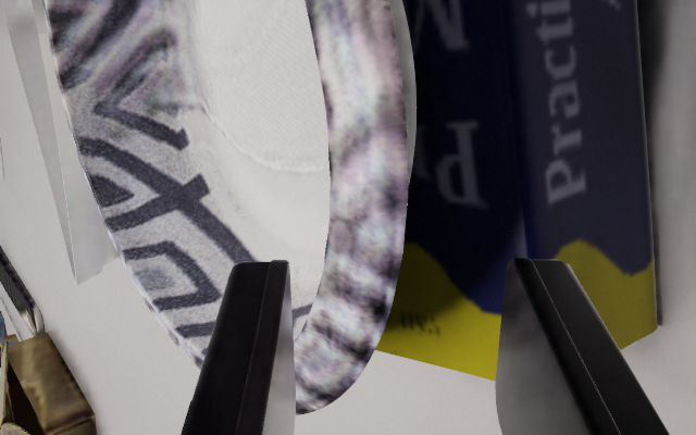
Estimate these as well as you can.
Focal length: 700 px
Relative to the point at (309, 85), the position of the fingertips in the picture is lower.
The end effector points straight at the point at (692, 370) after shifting 7cm to the right and 5cm down.
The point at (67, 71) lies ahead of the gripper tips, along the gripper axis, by 13cm.
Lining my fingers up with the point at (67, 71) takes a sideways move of 9cm to the left.
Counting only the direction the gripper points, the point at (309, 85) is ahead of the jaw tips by 10cm.
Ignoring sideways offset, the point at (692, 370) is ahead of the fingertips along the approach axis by 6cm.
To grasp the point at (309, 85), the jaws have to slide left.
